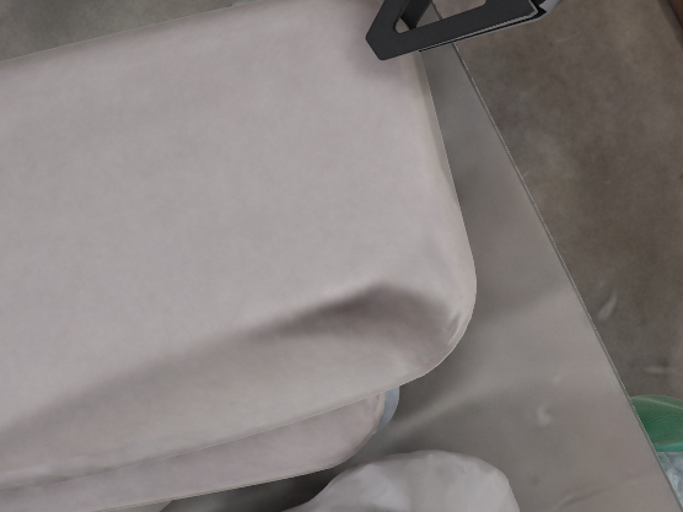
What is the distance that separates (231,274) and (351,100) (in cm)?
10.7

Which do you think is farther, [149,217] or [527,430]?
[527,430]

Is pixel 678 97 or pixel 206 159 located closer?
pixel 206 159

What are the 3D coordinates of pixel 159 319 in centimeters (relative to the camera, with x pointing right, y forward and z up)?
(-9.1, 41.4, -3.2)

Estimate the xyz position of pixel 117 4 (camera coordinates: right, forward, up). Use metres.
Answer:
(-0.364, 1.350, 0.408)

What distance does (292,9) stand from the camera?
0.432 m

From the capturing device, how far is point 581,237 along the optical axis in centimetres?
131.9

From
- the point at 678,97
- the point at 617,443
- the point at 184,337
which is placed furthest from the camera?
the point at 678,97

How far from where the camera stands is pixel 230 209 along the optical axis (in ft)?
1.364

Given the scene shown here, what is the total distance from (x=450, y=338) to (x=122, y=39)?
23.3cm

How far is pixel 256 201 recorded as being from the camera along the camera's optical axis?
417mm

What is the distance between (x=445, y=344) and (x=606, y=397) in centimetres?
20.9

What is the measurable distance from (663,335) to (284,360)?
1.049 m

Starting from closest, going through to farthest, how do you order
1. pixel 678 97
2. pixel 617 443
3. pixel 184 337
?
1. pixel 184 337
2. pixel 617 443
3. pixel 678 97

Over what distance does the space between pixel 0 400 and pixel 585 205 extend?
1068mm

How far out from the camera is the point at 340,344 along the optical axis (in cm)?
41.6

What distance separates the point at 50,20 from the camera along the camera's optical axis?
4.448 ft

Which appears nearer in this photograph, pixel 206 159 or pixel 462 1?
pixel 206 159

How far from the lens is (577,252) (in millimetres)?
1320

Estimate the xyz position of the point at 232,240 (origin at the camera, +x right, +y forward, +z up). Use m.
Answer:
(-0.054, 0.415, 0.008)

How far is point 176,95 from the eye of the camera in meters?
0.425

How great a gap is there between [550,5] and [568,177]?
92.6 centimetres

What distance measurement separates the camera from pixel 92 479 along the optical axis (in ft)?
1.613
